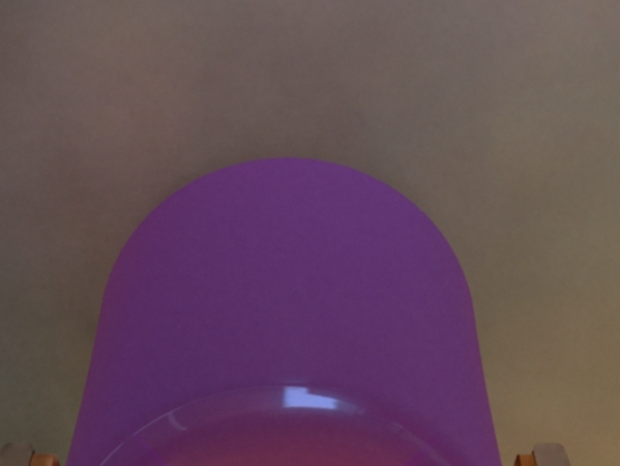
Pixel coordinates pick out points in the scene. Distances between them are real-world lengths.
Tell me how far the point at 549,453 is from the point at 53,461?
0.067 m

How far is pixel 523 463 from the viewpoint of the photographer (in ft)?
0.377

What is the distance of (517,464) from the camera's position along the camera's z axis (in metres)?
0.116

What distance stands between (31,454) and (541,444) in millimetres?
70

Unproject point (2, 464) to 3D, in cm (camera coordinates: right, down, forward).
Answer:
(-4.1, 3.1, 11.4)

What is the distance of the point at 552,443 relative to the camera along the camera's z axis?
0.117 meters

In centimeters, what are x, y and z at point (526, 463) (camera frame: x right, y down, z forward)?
(2.9, 3.1, 11.5)

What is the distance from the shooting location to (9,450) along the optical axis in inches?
4.54

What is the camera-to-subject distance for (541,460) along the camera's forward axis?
11.5 cm

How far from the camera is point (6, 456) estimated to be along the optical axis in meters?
0.115

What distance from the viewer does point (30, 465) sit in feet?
0.374

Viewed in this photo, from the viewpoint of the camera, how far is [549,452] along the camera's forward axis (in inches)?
4.55

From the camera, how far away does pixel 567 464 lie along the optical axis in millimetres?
114

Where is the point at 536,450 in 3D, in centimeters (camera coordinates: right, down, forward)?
(3.1, 3.0, 11.6)
